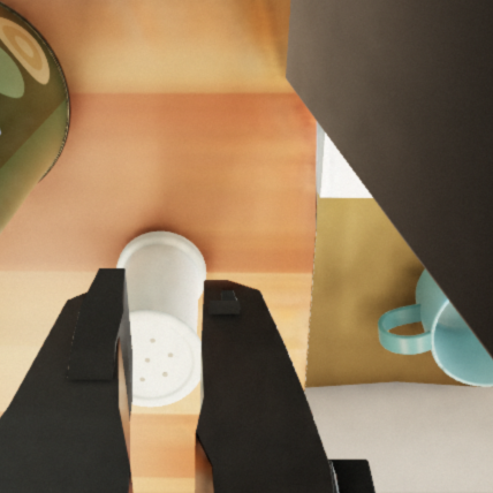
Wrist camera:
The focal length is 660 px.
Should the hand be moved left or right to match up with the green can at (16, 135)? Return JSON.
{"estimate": "left"}
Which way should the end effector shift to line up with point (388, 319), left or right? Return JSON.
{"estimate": "right"}
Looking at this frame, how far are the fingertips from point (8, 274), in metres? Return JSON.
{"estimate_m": 0.114}
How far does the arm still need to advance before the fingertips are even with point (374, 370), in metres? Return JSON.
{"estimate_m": 0.138}
